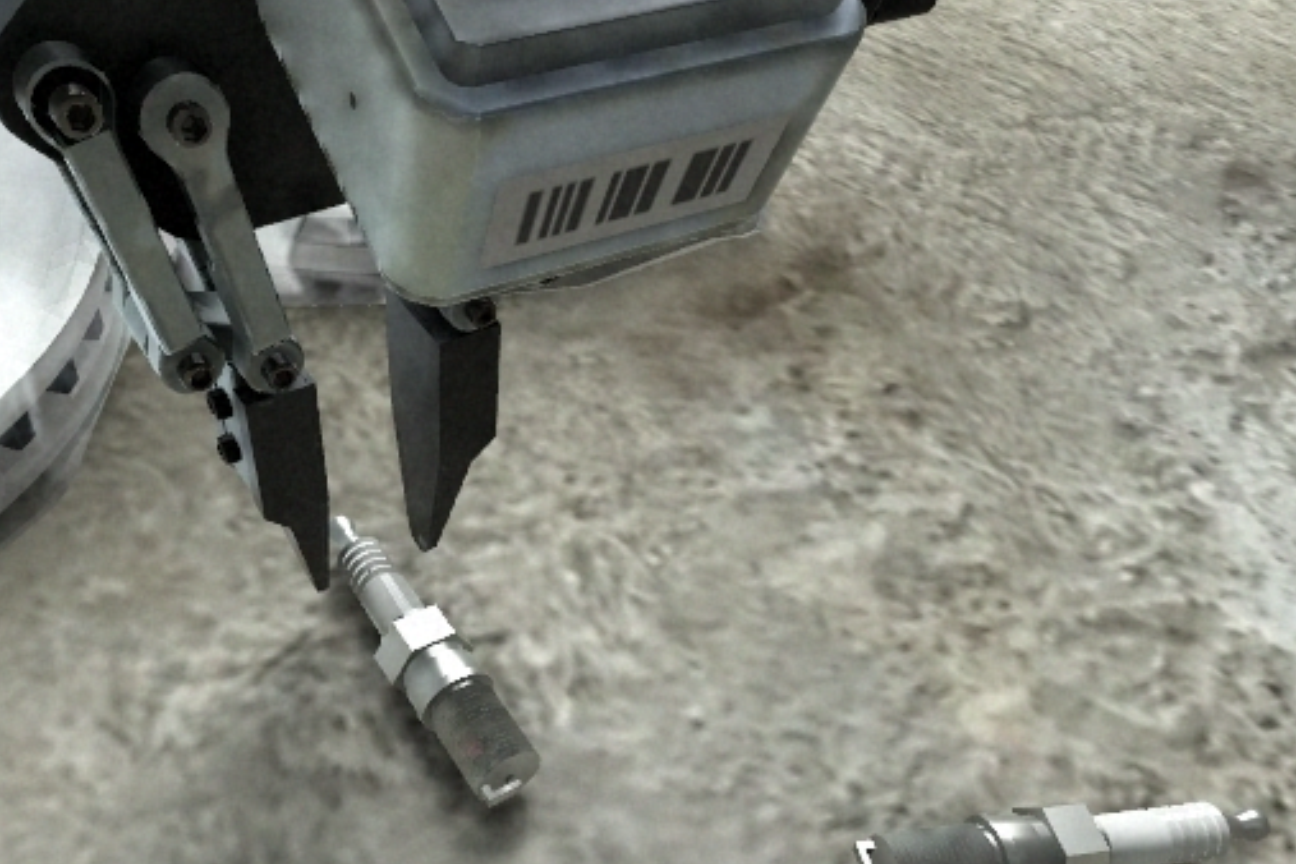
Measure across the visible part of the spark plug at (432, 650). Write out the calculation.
True size ≈ 1.8 cm
Opposite edges: (391, 682), (462, 628)
Size in the image = √((462 − 391)² + (682 − 628)²) = 89 px
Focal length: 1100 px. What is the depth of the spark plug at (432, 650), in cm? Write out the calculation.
Depth = focal length × true size ÷ size in the image = 1100 × 1.8 ÷ 89 = 22.2 cm
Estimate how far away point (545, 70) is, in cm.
8.2
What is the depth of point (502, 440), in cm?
27.4
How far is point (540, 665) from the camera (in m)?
0.230
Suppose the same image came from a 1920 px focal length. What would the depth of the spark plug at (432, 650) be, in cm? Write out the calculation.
Depth = focal length × true size ÷ size in the image = 1920 × 1.8 ÷ 89 = 38.8 cm
